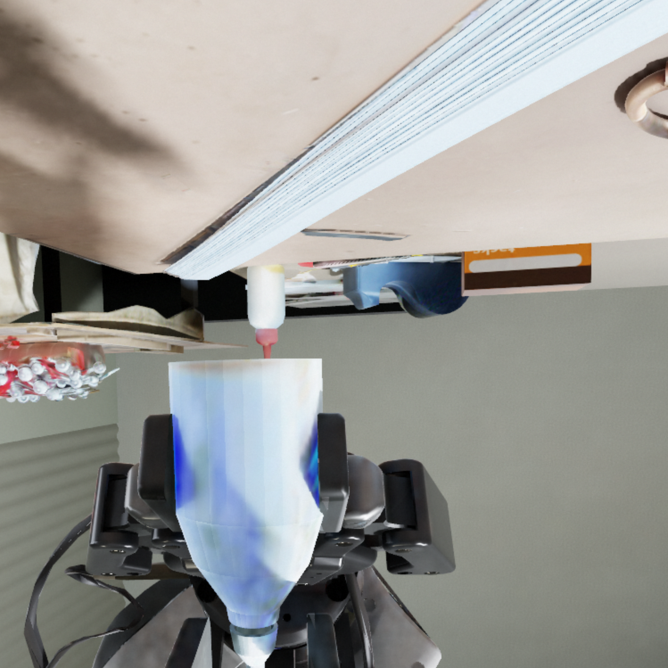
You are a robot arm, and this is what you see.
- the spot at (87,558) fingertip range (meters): 0.07
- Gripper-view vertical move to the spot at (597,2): up
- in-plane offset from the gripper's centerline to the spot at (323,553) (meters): right: 0.02 / up: 0.02
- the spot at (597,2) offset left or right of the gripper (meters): right: 0.09
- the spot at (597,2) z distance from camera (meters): 0.17
